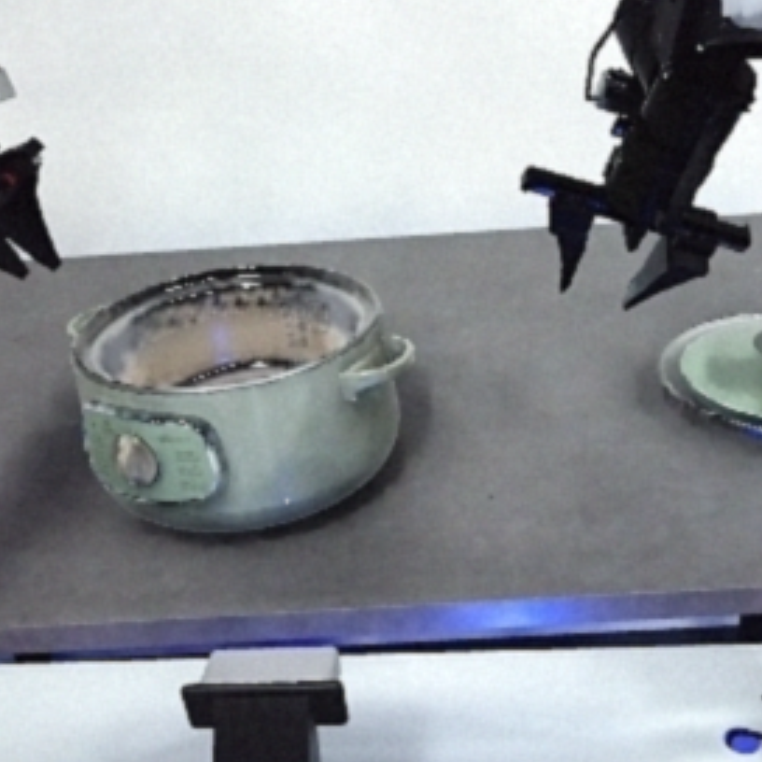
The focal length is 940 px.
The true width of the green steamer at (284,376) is 23.4cm.
